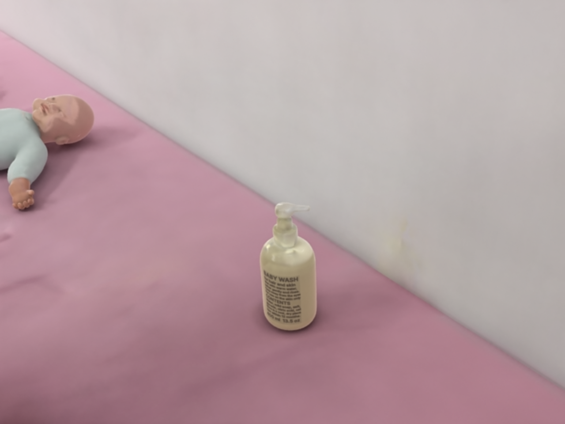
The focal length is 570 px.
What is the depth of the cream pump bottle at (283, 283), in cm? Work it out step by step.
Physical size ≈ 7.0 cm
Endpoints: (261, 284), (316, 282)
Apparent size = √((316 − 261)² + (284 − 282)²) = 55 px
Depth = focal length × physical size ÷ apparent size = 570 × 7.0 ÷ 55 = 72.5 cm
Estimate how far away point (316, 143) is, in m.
0.879
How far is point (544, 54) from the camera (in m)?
0.566
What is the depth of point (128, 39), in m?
1.256
